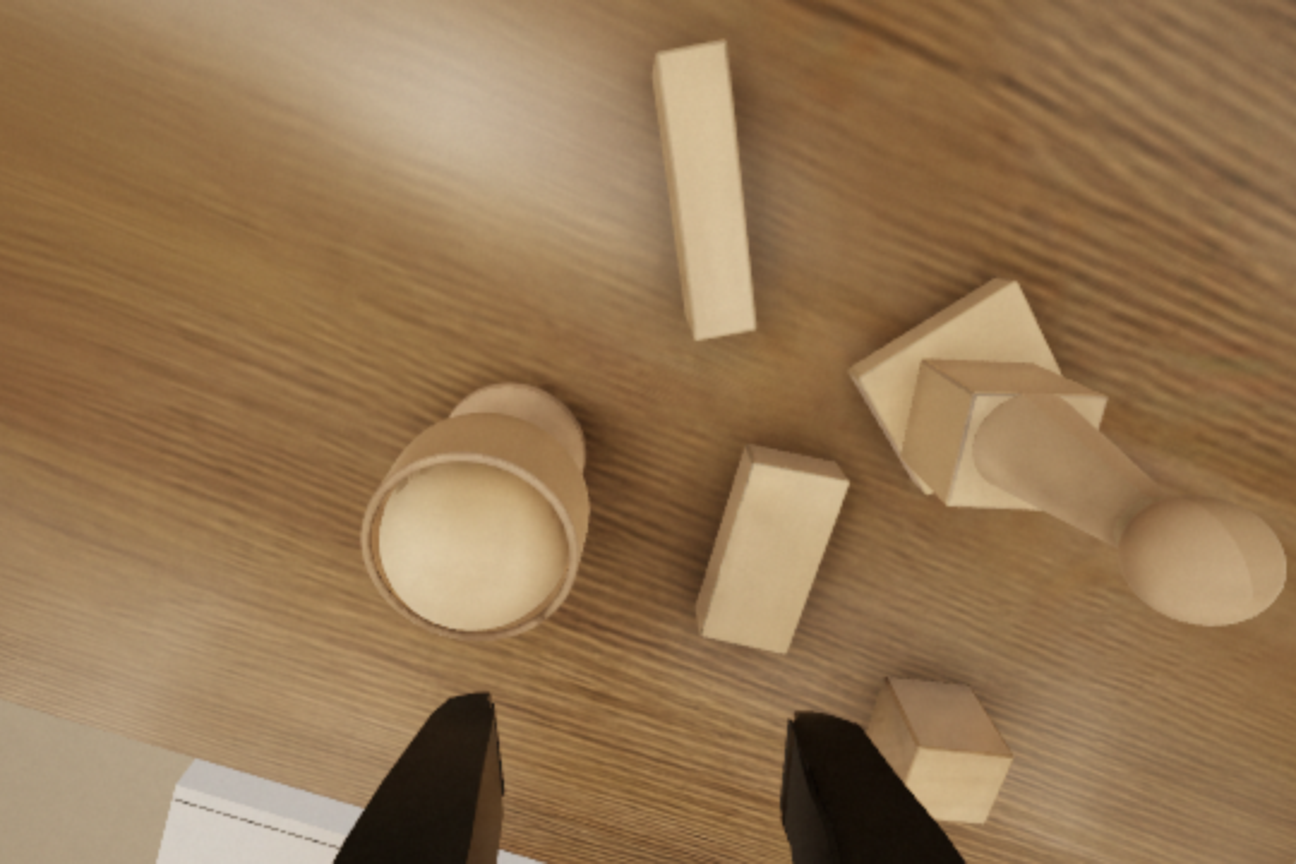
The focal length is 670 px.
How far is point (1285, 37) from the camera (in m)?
0.16
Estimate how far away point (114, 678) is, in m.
0.23
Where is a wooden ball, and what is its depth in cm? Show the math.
Pixel: (471, 548)
Endpoints: (408, 604), (530, 482)
Size in pixels = √((530 − 408)² + (604 − 482)²) = 173 px
Physical size ≈ 3.5 cm
Distance = focal length × physical size / size in pixels = 670 × 3.5 / 173 = 13.6 cm
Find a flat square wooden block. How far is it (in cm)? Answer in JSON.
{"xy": [889, 390], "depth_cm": 18.0}
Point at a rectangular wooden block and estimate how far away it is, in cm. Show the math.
Pixel: (800, 514)
Endpoints: (741, 645), (800, 453)
Size in pixels = √((800 − 741)² + (645 − 453)²) = 201 px
Physical size ≈ 6.2 cm
Distance = focal length × physical size / size in pixels = 670 × 6.2 / 201 = 20.7 cm
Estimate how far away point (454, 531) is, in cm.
13.0
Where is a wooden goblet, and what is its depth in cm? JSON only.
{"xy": [498, 438], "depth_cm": 14.3}
